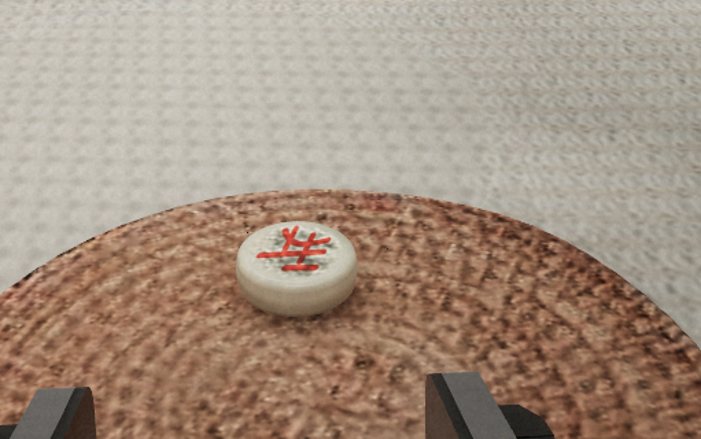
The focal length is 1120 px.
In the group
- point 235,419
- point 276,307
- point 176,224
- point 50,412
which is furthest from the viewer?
point 176,224

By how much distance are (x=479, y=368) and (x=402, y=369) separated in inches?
0.60

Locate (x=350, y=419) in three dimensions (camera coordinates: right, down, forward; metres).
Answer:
(0.000, 0.038, 0.212)

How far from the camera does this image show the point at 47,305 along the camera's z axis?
0.786 feet

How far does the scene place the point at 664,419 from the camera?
0.213 m

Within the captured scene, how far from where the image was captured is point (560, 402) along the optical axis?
217 millimetres

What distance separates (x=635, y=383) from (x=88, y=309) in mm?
113

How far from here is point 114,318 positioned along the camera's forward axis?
0.776ft

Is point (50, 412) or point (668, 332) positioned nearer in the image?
point (50, 412)

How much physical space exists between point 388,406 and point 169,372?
44 mm

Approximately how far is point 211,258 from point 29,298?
41 millimetres

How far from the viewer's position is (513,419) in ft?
0.485

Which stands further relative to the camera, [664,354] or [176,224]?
[176,224]

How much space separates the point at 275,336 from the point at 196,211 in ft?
0.169

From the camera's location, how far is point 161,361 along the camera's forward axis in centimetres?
22.5

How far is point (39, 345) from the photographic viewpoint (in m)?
0.229

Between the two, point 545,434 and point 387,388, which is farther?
point 387,388

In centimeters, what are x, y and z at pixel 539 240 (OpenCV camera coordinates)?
(4.4, 0.5, 26.3)

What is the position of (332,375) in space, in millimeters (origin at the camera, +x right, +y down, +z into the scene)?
(-4, 31, 223)

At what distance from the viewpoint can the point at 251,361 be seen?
0.741ft

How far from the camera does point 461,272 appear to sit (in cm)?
25.2

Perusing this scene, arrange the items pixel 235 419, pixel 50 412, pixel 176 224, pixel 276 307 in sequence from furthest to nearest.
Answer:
1. pixel 176 224
2. pixel 276 307
3. pixel 235 419
4. pixel 50 412

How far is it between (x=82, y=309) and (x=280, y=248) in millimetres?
44
